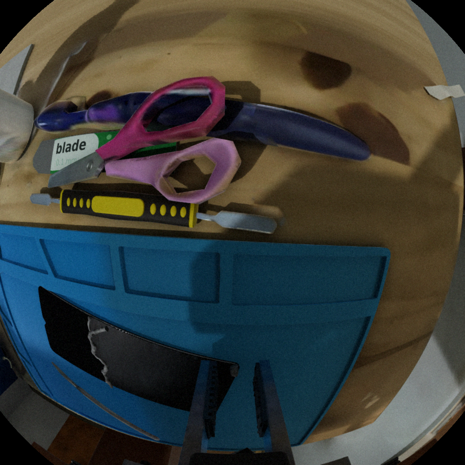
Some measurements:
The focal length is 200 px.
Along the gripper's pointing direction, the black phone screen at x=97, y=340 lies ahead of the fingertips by 8 millimeters.
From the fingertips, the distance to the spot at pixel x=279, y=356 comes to 31 millimeters.
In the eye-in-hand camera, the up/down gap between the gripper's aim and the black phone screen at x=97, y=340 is 7 millimeters up.
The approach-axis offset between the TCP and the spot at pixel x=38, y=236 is 9 millimeters.
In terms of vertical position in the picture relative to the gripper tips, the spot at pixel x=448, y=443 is further down.
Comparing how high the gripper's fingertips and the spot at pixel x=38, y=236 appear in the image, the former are lower.
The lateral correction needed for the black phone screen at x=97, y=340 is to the left.
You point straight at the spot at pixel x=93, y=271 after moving 88 millimeters left and 61 millimeters up.
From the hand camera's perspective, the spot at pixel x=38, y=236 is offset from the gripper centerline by 83 millimeters up.
